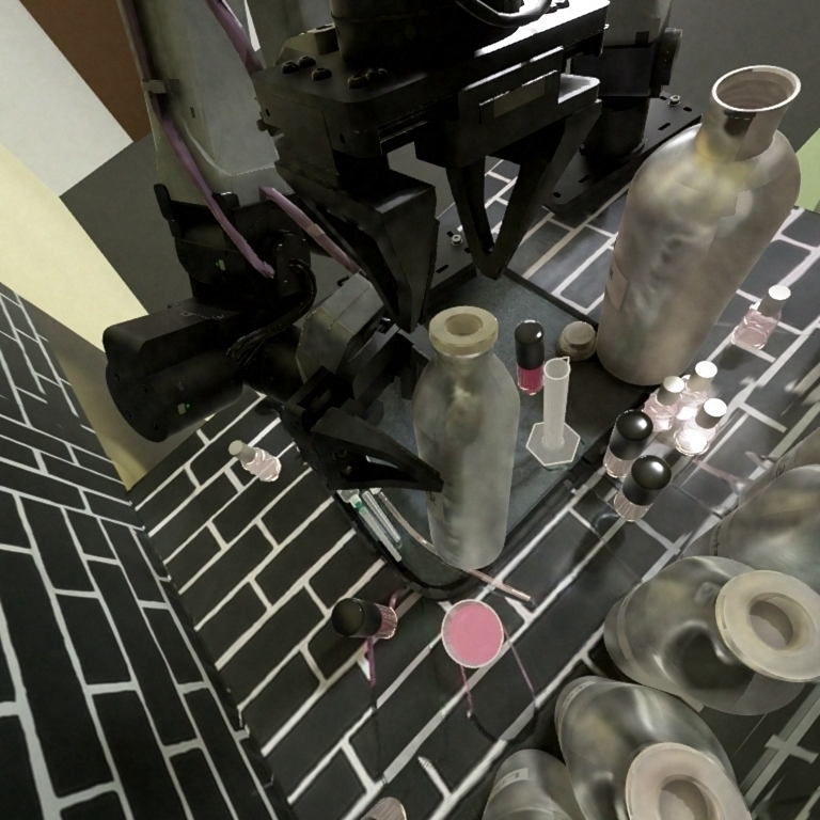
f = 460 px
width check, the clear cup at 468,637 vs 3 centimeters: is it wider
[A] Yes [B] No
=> A
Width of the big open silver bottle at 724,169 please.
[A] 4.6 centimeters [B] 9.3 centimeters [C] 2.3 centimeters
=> B
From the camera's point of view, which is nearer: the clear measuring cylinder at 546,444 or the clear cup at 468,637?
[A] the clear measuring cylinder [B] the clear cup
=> B
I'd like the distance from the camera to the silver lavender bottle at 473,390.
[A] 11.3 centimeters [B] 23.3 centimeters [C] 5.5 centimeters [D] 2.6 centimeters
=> B
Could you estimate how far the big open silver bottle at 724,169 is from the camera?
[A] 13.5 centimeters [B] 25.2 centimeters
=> B
